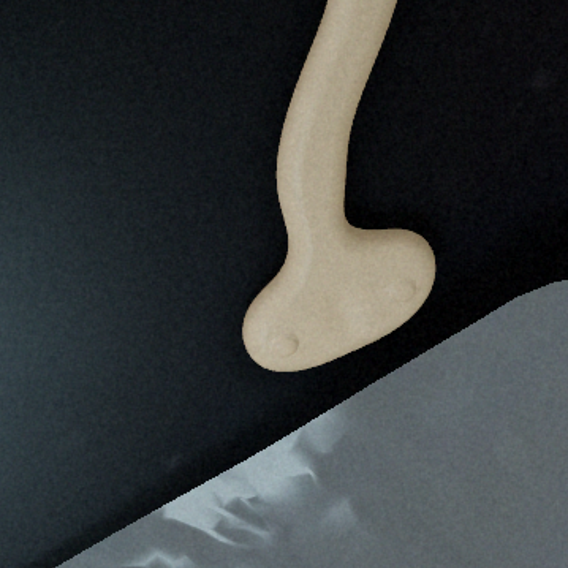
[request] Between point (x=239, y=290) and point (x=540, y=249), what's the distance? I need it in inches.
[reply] Roughly 1.3 inches.
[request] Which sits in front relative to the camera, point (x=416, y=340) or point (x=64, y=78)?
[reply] Point (x=64, y=78) is the nearer one.
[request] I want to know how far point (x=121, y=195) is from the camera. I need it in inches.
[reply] Depth: 5.9 inches.
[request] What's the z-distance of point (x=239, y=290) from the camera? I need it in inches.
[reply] That's 6.3 inches.
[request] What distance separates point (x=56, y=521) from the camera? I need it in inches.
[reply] Looks like 6.6 inches.
